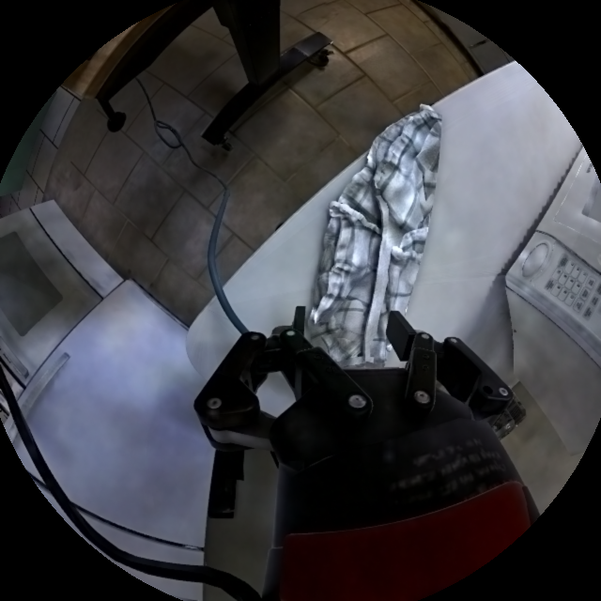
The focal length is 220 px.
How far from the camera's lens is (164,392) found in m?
0.705

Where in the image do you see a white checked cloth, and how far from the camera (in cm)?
[364, 237], 19.6 cm

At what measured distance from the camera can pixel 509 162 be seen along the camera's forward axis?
6.04 inches

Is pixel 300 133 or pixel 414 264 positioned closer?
pixel 414 264

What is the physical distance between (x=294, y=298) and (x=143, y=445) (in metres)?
0.750

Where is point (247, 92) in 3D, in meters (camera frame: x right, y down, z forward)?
(-0.180, -0.705, 0.503)

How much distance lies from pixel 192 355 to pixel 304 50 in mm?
975

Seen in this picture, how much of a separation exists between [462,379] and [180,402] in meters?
0.933

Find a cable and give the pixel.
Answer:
(211,259)

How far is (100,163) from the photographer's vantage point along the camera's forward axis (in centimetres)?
63.4

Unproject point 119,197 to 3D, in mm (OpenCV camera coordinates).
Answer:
(-882, -502, 748)

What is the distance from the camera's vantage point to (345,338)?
0.253m

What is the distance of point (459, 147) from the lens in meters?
0.154

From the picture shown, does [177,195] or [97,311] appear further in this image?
[177,195]

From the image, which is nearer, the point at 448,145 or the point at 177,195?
the point at 448,145

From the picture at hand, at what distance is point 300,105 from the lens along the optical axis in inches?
25.71

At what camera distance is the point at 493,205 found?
0.605 ft

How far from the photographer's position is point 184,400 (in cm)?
75.8

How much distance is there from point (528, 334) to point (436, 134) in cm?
32.8
